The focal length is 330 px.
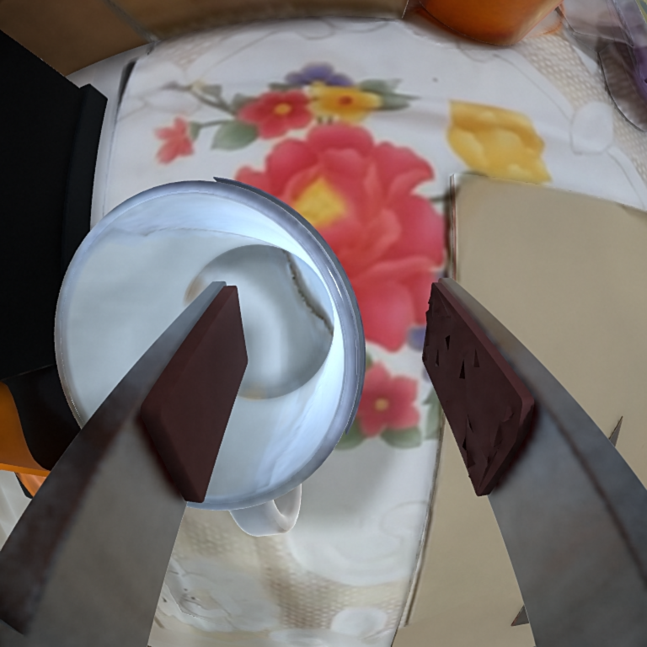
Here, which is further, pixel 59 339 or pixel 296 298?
pixel 296 298

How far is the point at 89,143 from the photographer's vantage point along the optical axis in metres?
0.142

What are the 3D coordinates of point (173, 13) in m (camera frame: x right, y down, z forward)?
(-0.091, -0.188, 0.120)

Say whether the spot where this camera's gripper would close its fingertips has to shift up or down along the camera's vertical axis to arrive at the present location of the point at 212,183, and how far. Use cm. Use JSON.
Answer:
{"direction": "up", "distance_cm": 3.0}

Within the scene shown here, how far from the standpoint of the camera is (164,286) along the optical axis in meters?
0.122

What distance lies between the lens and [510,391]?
0.038 m

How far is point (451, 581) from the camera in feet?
0.573

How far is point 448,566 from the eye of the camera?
0.173 metres

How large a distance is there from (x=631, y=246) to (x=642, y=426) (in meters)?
0.141

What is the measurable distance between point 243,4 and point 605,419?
1.162ft

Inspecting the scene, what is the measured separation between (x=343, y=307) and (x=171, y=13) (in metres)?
0.215

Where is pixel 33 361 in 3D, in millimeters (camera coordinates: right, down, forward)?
(-143, 19, 116)

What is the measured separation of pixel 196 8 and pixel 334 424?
23.0 centimetres

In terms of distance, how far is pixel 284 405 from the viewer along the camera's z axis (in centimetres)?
13.6

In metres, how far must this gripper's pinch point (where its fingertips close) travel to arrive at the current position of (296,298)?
0.079

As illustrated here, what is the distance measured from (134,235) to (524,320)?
0.180 metres

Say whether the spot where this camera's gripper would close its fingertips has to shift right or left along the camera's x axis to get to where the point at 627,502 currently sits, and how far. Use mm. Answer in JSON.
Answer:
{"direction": "right", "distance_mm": 27}

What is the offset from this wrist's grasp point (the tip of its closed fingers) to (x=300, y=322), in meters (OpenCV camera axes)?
(-0.013, -0.001, 0.077)

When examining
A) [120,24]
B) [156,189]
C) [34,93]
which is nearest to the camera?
[156,189]

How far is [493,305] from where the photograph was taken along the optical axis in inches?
6.09

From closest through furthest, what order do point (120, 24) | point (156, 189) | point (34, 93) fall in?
point (156, 189)
point (34, 93)
point (120, 24)

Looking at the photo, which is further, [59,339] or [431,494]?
[431,494]

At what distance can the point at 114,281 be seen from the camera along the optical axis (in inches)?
3.41

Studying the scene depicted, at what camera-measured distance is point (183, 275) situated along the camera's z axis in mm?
132

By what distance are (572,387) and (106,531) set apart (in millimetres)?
222

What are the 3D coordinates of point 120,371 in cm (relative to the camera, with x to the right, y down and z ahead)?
(-6.8, 1.6, 9.5)
